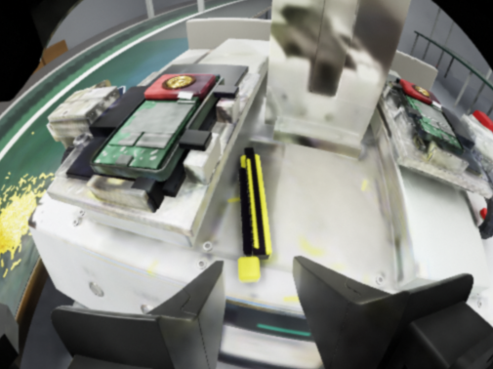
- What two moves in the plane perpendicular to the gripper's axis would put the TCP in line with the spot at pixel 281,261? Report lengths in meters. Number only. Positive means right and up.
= [+0.025, -0.028]
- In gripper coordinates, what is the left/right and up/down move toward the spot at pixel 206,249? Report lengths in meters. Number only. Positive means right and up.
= [-0.034, -0.021]
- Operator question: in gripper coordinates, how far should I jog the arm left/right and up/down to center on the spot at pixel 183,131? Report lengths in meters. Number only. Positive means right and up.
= [-0.042, +0.068]
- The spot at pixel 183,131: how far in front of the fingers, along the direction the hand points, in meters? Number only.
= 0.042
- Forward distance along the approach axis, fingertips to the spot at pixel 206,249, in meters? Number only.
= 0.067
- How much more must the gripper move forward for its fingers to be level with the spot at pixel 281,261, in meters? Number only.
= 0.059
